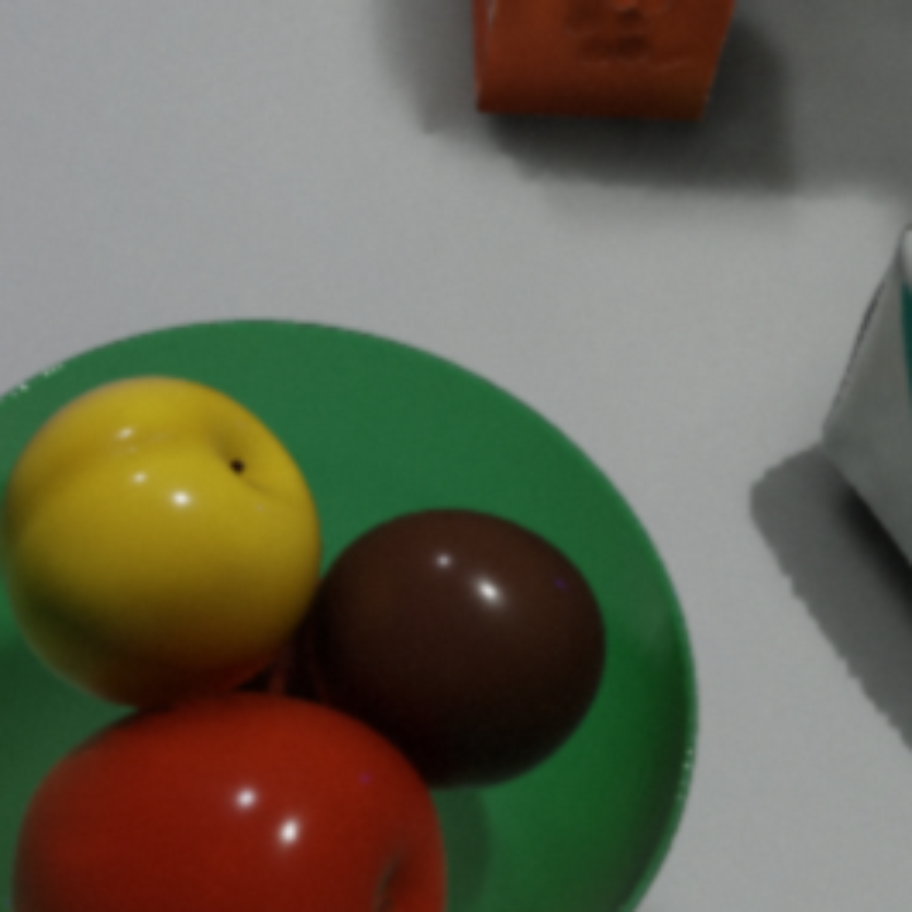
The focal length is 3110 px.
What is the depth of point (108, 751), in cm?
56.2
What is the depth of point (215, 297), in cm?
69.5
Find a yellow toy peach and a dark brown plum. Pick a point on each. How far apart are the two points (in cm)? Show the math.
Yellow toy peach: at (125, 528), depth ≈ 54.6 cm
Dark brown plum: at (493, 703), depth ≈ 55.9 cm
Gap across the image ≈ 7.3 cm
Depth gap = 55.9 - 54.6 = 1.3 cm
Distance = sqrt(gap across the image^2 + depth gap^2) = sqrt(7.3^2 + 1.3^2) = 7.4 cm
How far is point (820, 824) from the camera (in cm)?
63.3
